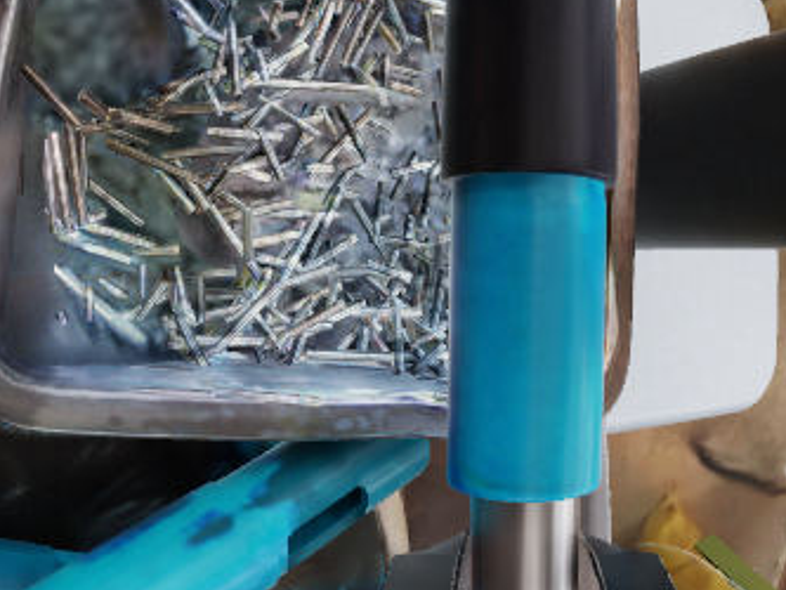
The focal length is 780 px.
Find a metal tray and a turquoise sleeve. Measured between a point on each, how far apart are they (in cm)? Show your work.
Metal tray: pixel (166, 416), depth ≈ 16.0 cm
Turquoise sleeve: pixel (551, 253), depth ≈ 13.5 cm
Offset in the image plane ≈ 9.0 cm
Depth offset = 16.0 - 13.5 = 2.5 cm
Distance = √(offset in the image plane² + depth offset²) = √(9.0² + 2.5²) = 9.3 cm
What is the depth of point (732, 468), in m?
1.132
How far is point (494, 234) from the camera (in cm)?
13.6
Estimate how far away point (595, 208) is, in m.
0.141
